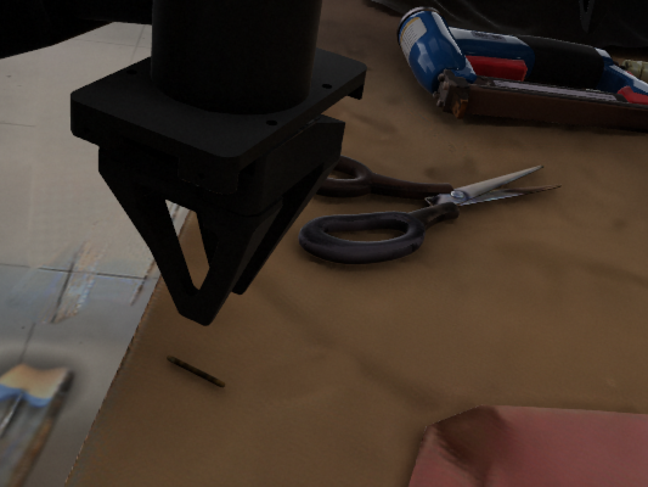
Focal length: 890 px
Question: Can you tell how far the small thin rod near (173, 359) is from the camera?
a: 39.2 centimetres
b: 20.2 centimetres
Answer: a

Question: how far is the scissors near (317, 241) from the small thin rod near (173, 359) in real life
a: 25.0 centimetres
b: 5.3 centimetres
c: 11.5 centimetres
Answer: c

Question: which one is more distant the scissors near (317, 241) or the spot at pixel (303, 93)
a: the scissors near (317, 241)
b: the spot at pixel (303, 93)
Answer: a

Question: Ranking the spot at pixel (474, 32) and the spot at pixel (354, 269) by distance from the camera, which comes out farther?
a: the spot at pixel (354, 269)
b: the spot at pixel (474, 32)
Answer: b

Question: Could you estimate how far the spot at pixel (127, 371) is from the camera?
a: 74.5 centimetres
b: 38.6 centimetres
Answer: b

